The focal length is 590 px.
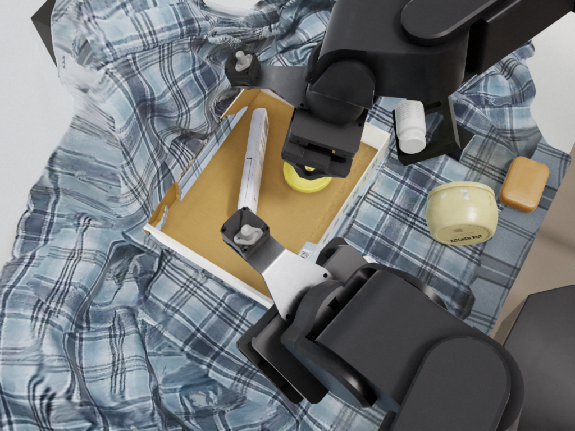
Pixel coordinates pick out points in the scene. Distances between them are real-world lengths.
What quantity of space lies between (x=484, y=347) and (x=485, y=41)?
0.256 m

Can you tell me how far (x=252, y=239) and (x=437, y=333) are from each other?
13.9 cm

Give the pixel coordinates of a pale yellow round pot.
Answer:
[456, 212]

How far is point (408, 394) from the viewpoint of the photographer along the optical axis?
0.948 ft

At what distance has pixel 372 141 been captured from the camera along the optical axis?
711mm

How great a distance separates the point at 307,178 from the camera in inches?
24.69

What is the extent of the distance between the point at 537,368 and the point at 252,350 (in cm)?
82.8

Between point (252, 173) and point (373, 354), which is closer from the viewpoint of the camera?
point (373, 354)

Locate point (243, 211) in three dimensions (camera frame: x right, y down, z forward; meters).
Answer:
(-0.030, -0.003, 0.405)

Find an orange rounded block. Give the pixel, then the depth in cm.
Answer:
(516, 184), 66.8 cm

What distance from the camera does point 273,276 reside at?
412 millimetres

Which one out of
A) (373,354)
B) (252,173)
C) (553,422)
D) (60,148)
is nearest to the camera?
(373,354)

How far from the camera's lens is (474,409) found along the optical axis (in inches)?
10.91

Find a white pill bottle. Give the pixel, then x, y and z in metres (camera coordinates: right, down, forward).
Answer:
(407, 116), at (0.138, -0.113, 0.674)

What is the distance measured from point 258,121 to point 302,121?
171 mm

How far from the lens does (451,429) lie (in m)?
0.275

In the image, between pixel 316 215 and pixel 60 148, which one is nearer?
pixel 60 148

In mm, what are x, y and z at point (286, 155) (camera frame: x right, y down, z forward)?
(-1, -57, 554)

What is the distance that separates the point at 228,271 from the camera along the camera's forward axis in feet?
2.199

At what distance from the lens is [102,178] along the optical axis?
0.587m

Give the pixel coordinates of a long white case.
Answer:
[252, 193]
